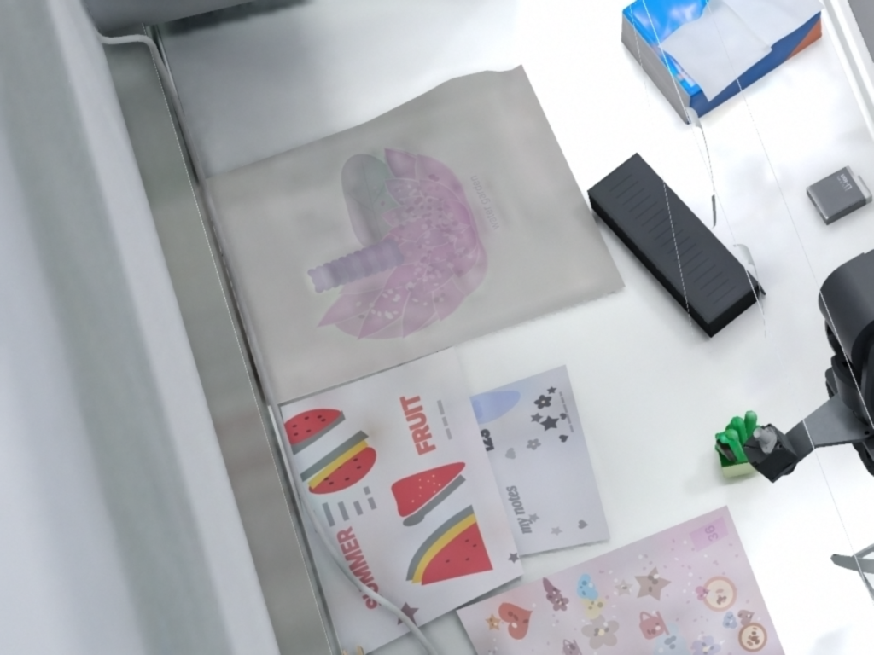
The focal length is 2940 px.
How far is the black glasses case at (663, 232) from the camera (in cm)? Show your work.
True size ≈ 15.8 cm
Endpoints: (609, 173), (739, 315)
Apparent size = √((739 − 609)² + (315 − 173)²) = 193 px
Distance = focal length × true size / apparent size = 2940 × 15.8 / 193 = 240.7 cm
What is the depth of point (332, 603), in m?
2.315
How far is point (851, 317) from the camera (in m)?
1.880
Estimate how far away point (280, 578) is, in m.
2.291
